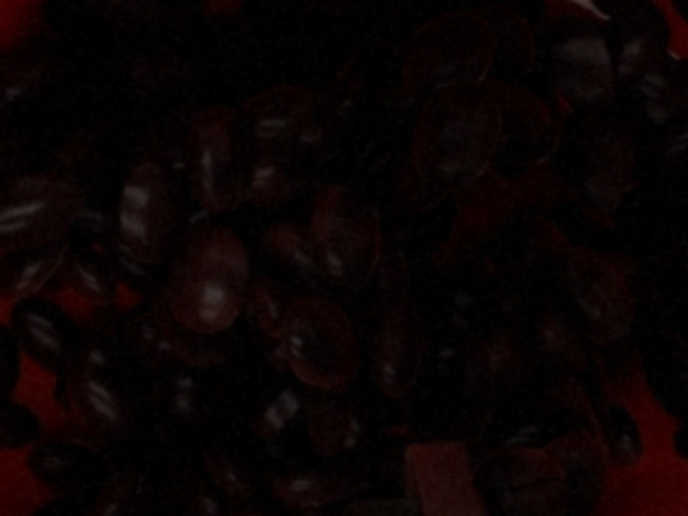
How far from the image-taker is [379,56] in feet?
0.585

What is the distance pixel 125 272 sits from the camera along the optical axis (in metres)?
0.196

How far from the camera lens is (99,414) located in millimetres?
197

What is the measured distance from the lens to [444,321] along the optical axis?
0.643 ft

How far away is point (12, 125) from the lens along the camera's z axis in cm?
17.7

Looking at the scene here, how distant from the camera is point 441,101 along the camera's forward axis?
166 millimetres

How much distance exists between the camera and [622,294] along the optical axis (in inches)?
7.41

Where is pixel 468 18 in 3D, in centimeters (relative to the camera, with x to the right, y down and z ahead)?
(1.1, -2.2, 17.1)

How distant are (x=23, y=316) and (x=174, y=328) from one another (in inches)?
1.04

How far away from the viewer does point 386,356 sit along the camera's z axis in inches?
7.05

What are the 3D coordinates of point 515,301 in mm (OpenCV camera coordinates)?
(17, 4, 190)

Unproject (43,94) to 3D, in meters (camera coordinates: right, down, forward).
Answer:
(-0.029, -0.016, 0.179)

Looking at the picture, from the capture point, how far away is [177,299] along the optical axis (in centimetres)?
17.5
